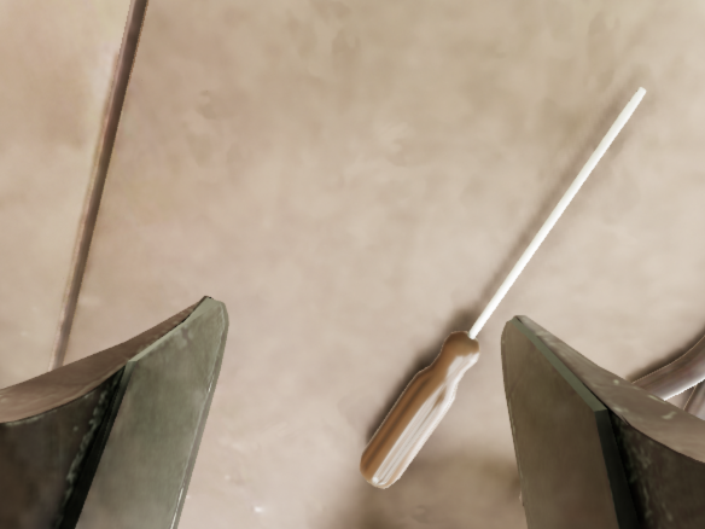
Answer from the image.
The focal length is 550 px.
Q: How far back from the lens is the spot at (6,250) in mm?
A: Approx. 219 millimetres.
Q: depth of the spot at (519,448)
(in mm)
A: Approx. 130 millimetres.
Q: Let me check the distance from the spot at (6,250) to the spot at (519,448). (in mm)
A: Approx. 205 millimetres.
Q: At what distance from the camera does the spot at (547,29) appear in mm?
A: Approx. 180 millimetres.
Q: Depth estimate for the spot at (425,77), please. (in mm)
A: Approx. 187 millimetres.
